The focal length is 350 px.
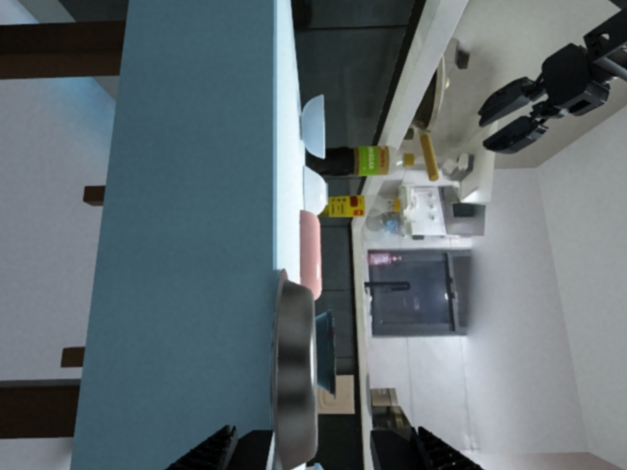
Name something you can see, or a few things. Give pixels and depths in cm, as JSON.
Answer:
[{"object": "metal dish", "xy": [290, 336], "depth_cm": 17.4}, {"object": "yellow oil bottle", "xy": [372, 204], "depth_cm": 73.5}, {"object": "white bowl", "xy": [315, 108], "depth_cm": 52.6}]

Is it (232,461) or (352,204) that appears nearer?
(232,461)

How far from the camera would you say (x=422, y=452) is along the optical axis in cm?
12.2

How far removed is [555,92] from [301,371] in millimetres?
526

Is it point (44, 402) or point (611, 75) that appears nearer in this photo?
point (44, 402)

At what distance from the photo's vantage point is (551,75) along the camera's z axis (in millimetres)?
482

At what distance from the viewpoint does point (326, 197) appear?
645 millimetres

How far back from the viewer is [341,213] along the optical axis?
0.743 meters

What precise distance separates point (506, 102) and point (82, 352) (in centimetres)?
85.6

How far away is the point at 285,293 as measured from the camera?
19.5 centimetres

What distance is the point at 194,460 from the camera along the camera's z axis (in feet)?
0.393

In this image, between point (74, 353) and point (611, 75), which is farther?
point (74, 353)

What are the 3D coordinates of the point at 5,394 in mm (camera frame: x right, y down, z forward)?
(-222, 115, 253)

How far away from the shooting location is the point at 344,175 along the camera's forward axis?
78.3 centimetres

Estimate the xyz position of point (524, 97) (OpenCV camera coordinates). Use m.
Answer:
(0.329, -0.214, 0.539)

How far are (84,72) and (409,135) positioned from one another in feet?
5.183

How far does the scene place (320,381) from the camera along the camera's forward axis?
1.891 ft

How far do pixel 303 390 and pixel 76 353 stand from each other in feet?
2.165
